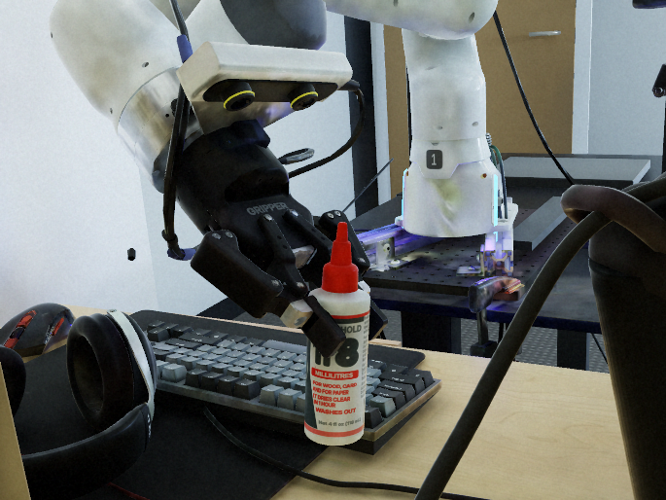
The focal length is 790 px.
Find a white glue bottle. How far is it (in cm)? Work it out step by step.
Location: (337, 386)
Opposite edges: (333, 445), (339, 292)
Size in the image = √((339 - 333)² + (445 - 292)²) = 153 px
Actual size ≈ 10.4 cm
Depth = focal length × actual size / size in the image = 790 × 10.4 / 153 = 53.7 cm
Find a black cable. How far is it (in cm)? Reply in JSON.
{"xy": [446, 467], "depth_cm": 22.8}
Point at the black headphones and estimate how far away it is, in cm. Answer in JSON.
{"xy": [123, 406], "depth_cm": 67.2}
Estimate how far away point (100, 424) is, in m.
0.683
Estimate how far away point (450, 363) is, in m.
0.821
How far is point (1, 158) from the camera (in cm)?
136.7
